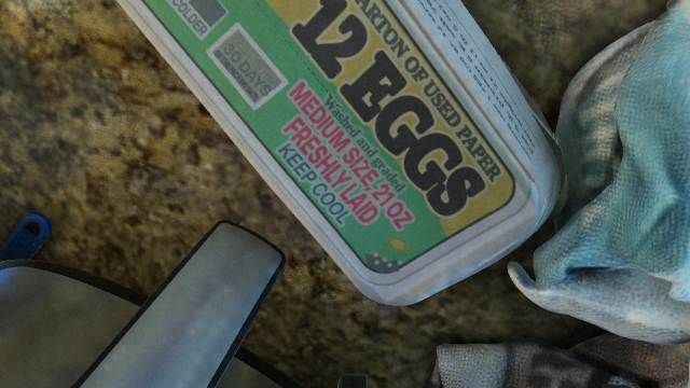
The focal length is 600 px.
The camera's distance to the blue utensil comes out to 342 millimetres.
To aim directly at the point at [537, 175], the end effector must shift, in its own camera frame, up.
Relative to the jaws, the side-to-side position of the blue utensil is 222 millimetres left.
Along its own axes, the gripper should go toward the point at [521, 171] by 25 millimetres right and 57 millimetres up.
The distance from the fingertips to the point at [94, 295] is 190 millimetres.
